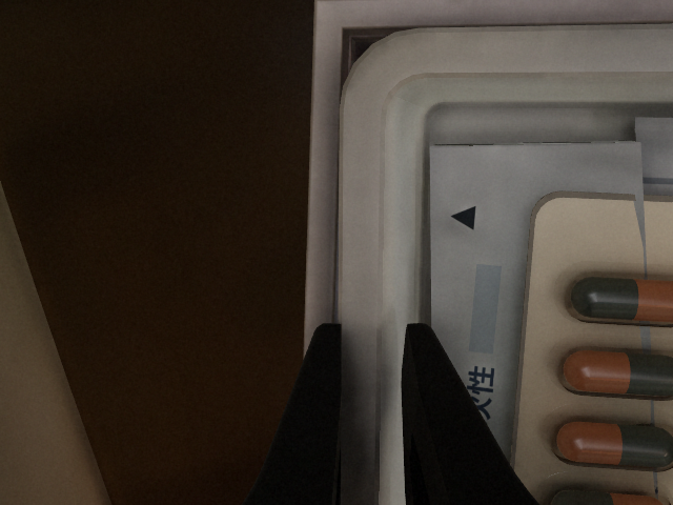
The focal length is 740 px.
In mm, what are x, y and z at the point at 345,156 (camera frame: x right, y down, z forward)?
(1, -13, 100)

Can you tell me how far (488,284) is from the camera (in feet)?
0.399

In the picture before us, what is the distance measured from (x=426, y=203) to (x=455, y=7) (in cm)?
3.4

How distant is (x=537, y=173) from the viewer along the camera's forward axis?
4.61 inches

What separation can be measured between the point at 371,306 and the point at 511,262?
0.030 meters

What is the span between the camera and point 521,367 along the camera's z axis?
0.121 meters

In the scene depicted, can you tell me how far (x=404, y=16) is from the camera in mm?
115

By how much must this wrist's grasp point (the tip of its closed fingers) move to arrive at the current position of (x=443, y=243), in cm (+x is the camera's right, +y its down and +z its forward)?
(1.2, -1.6, 1.2)

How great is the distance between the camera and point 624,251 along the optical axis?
0.382 feet

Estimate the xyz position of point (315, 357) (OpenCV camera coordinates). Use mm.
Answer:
(-3, 13, 95)

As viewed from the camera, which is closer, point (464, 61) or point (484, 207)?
point (464, 61)

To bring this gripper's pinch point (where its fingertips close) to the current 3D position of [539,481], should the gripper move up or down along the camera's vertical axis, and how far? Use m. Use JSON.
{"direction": "down", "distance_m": 0.024}

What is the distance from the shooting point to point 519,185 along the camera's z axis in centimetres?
11.8

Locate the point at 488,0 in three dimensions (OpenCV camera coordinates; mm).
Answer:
(23, -38, 112)

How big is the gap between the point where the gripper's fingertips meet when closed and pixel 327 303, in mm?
14

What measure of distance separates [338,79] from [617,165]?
0.150ft

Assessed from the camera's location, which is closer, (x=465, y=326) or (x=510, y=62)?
(x=510, y=62)

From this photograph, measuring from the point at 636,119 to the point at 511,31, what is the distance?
35 millimetres

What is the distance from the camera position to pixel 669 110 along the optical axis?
0.399 ft

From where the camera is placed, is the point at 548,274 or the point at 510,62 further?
the point at 548,274

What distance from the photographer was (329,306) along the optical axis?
4.76 inches

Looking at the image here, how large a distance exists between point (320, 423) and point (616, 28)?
0.060 metres

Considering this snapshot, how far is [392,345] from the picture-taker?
0.113 m

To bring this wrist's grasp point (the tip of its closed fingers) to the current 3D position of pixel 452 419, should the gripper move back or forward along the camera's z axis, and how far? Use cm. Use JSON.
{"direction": "back", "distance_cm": 2.6}
